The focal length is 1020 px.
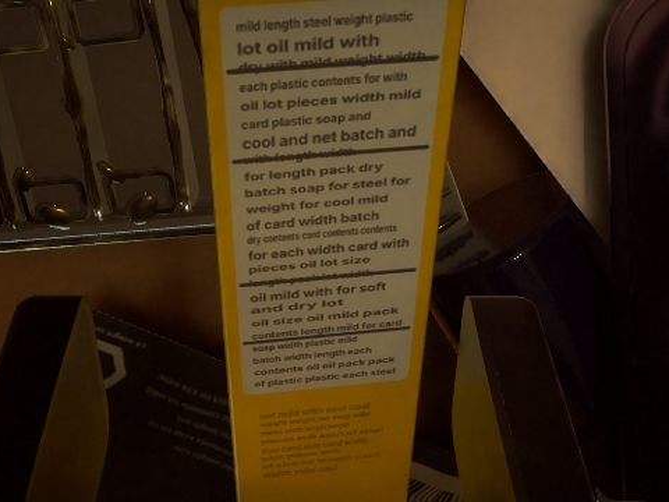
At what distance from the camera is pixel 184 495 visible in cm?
18.9

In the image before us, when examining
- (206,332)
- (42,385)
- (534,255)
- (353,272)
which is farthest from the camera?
(206,332)

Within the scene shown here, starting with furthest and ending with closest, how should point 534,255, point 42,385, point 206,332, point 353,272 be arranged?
1. point 206,332
2. point 534,255
3. point 353,272
4. point 42,385

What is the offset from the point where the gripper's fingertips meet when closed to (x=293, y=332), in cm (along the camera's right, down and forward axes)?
(0.1, -0.1, 1.1)

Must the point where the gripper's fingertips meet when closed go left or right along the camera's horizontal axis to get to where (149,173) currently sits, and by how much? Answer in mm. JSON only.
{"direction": "left", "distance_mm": 25}

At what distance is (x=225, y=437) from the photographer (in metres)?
0.186

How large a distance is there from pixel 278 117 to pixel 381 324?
0.035 m

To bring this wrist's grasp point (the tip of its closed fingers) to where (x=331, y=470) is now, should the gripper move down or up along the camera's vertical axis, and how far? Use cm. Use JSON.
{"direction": "down", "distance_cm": 2.1}

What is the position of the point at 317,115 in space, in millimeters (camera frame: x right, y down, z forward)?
(-2, -14, 106)

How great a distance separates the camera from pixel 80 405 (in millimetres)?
105

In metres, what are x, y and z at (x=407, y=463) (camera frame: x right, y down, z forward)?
(0.011, 0.031, 0.150)

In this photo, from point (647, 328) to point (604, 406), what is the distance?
2.2 centimetres

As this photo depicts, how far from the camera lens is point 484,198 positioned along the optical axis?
0.186 meters

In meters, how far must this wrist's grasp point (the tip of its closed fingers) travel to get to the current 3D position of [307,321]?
0.011

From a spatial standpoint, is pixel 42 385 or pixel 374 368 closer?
pixel 42 385

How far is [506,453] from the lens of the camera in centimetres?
9.0

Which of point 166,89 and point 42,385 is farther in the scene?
point 166,89

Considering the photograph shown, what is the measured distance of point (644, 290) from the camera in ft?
0.482

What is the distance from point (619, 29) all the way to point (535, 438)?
65mm

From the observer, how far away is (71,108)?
162 millimetres

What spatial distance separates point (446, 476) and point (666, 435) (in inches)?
1.97

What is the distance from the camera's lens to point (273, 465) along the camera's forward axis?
0.145 m

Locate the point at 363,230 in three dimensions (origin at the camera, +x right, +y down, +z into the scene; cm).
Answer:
(0.3, -0.2, 11.8)

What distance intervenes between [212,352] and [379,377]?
0.075m

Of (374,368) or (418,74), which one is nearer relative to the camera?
(418,74)

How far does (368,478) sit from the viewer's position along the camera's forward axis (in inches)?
5.95

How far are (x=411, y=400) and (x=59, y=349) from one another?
0.187 feet
